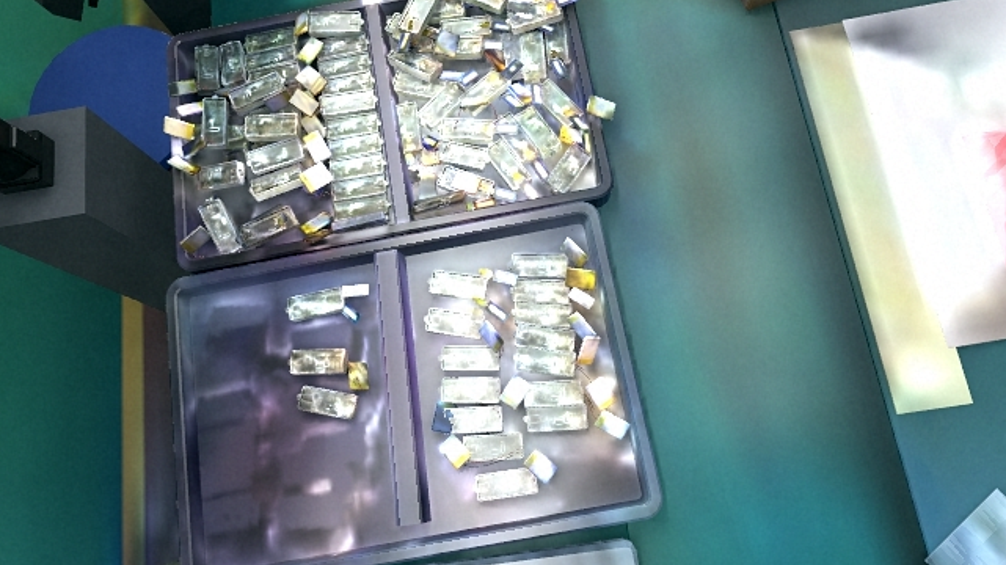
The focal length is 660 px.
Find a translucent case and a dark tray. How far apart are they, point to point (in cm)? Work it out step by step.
Translucent case: pixel (331, 364), depth ≈ 67.1 cm
Dark tray: pixel (273, 455), depth ≈ 66.7 cm
Gap across the image ≈ 10.9 cm
Depth gap = 67.1 - 66.7 = 0.4 cm
Distance = sqrt(gap across the image^2 + depth gap^2) = sqrt(10.9^2 + 0.4^2) = 10.9 cm
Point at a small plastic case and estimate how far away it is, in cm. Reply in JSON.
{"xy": [550, 14], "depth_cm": 72.9}
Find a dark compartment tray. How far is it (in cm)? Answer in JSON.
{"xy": [244, 206], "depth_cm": 73.2}
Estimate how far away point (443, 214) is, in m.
0.693
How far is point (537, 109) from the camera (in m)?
0.732
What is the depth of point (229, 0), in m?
0.808
